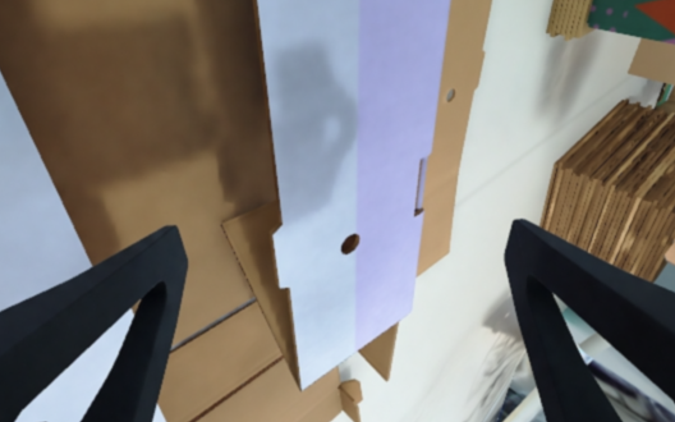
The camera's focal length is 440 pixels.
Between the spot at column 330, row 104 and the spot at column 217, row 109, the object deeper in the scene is the spot at column 217, row 109.
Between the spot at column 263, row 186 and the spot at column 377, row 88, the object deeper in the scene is the spot at column 263, row 186.
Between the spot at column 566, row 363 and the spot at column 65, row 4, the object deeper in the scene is the spot at column 65, row 4.
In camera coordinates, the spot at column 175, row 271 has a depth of 11.4 cm.
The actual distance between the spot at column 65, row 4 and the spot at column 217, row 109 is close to 7.8 cm.
